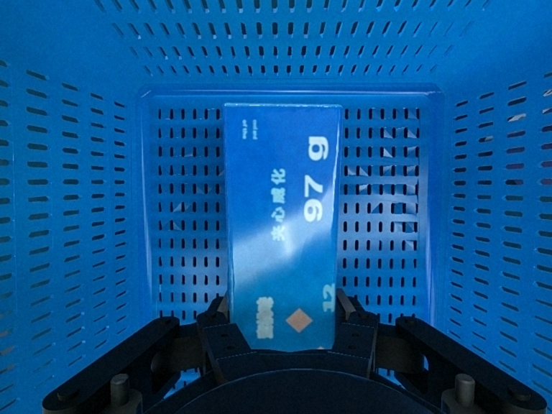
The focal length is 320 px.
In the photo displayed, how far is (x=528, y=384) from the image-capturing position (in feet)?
0.49

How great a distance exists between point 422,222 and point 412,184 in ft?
0.08

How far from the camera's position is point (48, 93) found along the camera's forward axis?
0.15 metres

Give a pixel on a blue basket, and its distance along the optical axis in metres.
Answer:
(84,47), 0.161 metres

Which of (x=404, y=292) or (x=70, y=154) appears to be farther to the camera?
(x=404, y=292)

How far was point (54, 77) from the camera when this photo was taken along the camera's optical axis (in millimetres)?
150

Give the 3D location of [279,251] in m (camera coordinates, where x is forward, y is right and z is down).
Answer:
(0.144, 0.001, 0.020)

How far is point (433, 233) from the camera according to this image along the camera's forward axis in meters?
0.21

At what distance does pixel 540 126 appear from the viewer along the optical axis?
0.14 meters

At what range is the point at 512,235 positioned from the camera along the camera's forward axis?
15.8cm

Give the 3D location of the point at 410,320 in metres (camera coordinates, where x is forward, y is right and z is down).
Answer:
(0.133, 0.055, 0.047)

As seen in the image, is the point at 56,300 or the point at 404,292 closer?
the point at 56,300

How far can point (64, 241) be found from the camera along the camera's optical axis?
15.8cm

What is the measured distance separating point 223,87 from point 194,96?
0.02 metres

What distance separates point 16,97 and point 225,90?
0.352 feet

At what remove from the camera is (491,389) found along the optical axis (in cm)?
9.1

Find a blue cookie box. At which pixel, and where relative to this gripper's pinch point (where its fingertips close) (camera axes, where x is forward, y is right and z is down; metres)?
(302,192), offset (-0.040, 0.007, -0.063)

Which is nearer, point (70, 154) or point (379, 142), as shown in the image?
point (70, 154)

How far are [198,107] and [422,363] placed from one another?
18.4 cm
